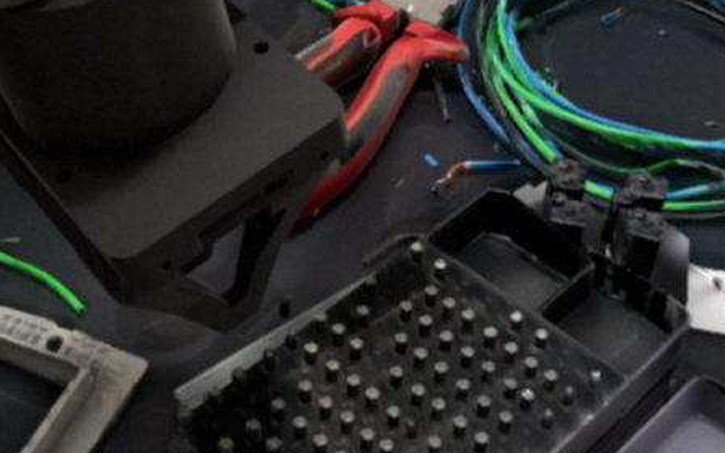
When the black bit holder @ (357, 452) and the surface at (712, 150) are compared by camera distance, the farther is the surface at (712, 150).
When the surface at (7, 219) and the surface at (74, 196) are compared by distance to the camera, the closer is the surface at (74, 196).
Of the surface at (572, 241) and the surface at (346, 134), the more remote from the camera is the surface at (572, 241).
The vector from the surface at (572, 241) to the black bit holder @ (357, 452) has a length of 11.7 centimeters.
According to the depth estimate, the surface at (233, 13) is 29.4 centimeters from the camera.
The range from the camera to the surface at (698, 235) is 47.4 centimeters.
